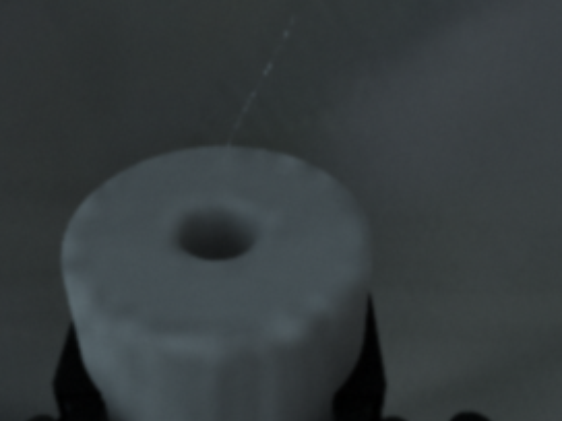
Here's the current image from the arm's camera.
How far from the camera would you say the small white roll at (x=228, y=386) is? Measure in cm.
Its depth is about 9.1 cm.
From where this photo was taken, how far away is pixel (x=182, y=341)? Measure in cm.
The camera is 8.7 cm from pixel (x=182, y=341).
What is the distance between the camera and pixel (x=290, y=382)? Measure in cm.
Estimated at 9.4 cm.
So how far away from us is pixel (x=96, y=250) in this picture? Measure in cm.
Roughly 9.8 cm.
